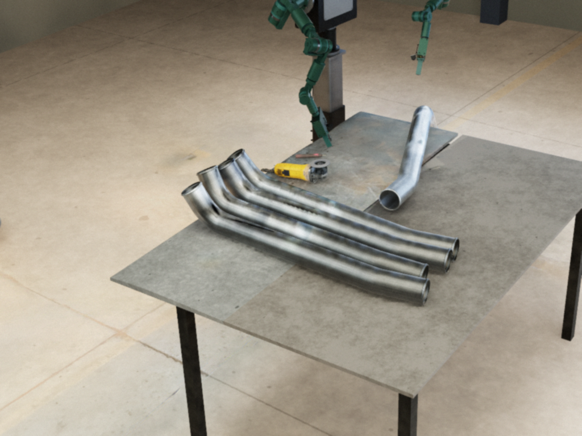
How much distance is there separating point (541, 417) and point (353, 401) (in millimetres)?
875

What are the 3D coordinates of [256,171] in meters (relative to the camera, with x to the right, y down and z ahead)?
(-0.161, -0.213, 4.480)

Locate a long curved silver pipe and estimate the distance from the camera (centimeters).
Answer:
(422, 127), 491.5 centimeters

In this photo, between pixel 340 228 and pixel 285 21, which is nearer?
pixel 340 228

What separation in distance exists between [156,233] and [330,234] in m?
2.43

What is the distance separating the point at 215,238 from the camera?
4.19 m

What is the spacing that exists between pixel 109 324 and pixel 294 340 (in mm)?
2044

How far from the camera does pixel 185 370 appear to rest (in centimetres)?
410.2

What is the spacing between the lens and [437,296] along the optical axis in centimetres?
374.8

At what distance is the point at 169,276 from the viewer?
12.902 ft

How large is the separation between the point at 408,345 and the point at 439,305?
0.924 feet

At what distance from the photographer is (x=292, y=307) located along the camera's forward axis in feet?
12.20

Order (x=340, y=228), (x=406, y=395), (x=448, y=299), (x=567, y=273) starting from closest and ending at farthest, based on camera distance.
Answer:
(x=406, y=395) → (x=448, y=299) → (x=340, y=228) → (x=567, y=273)

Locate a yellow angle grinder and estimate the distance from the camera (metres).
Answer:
(310, 172), 4.581 metres

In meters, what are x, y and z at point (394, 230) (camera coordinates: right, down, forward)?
(0.425, 0.050, 4.016)

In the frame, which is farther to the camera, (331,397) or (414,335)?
(331,397)

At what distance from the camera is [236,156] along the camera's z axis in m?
4.53

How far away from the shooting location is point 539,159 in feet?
15.60

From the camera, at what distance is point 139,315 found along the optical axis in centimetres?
537.4
